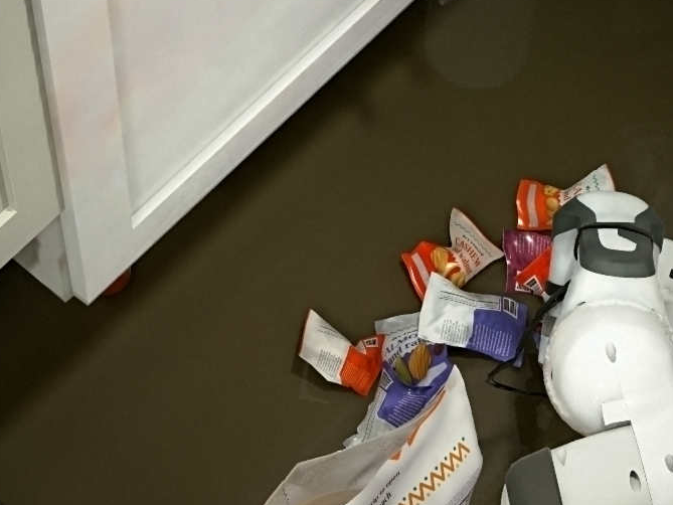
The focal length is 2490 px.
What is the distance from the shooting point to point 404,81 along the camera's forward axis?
2682mm

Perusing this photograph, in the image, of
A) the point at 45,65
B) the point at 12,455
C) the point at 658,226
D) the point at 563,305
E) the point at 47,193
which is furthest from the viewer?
the point at 12,455

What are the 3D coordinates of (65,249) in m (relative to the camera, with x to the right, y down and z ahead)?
(-0.217, -0.002, 2.004)

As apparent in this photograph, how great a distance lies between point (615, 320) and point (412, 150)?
0.785 meters

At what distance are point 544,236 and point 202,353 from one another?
371 millimetres

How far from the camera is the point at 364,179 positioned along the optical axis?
8.616 ft

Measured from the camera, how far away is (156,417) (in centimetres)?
249.6

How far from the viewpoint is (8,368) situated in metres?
2.518

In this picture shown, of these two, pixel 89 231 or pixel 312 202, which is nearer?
pixel 89 231

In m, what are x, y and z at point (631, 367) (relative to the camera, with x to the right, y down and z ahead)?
(0.220, 0.086, 1.859)

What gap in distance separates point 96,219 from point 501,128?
79.3 cm

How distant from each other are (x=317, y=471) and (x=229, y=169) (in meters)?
0.317

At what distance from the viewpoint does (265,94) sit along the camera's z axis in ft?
6.879

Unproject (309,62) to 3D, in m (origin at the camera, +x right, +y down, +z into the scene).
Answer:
(-0.023, -0.161, 2.112)

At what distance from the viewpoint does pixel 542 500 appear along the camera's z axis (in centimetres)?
180.8

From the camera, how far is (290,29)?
205.2 centimetres

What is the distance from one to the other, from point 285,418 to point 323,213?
0.777ft

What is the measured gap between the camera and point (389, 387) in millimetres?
2475

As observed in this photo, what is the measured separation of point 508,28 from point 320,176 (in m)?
0.277

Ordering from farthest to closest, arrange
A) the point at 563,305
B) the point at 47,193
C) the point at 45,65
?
the point at 563,305
the point at 47,193
the point at 45,65

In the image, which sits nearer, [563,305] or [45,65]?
[45,65]

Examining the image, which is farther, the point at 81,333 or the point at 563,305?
the point at 81,333

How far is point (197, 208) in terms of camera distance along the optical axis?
2606 millimetres
